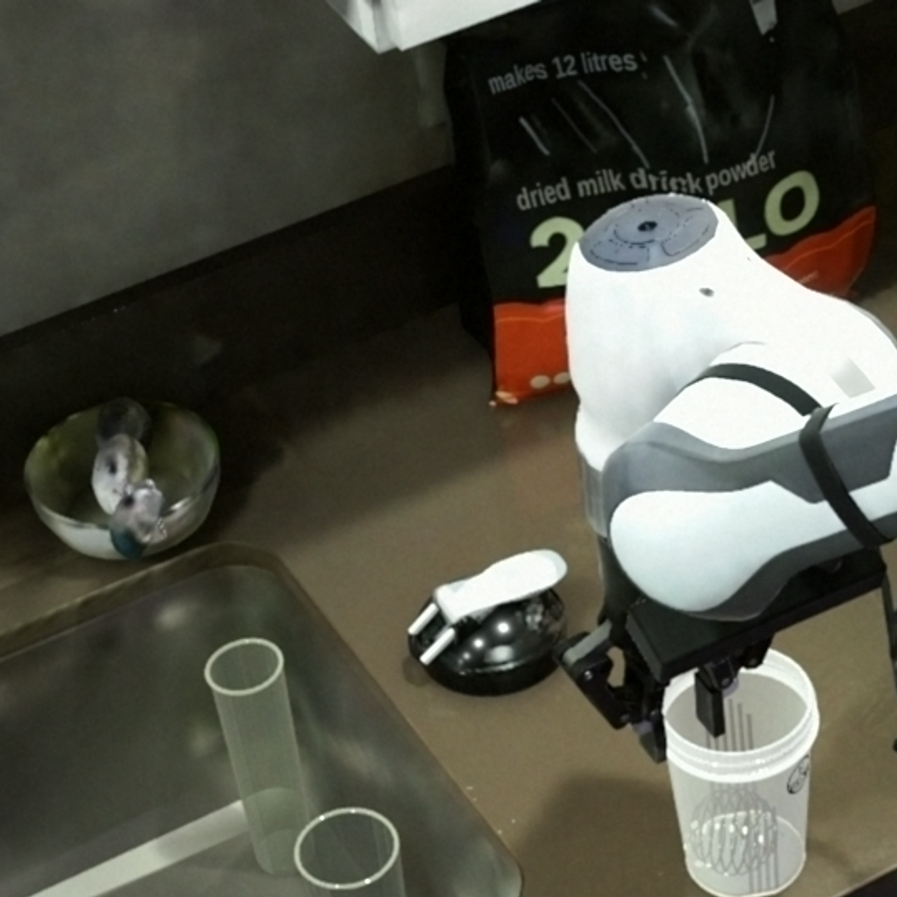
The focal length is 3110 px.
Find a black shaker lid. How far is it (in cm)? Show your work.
Pixel: (505, 623)
Edges: (421, 662), (564, 605)
Size in the image = sqrt((564 - 421)^2 + (662 - 605)^2) = 154 px
Physical size: about 10.0 cm
Depth = focal length * physical size / size in the image = 3110 * 10.0 / 154 = 201.9 cm
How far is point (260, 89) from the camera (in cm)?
204.7
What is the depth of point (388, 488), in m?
2.08
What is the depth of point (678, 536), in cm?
141.7
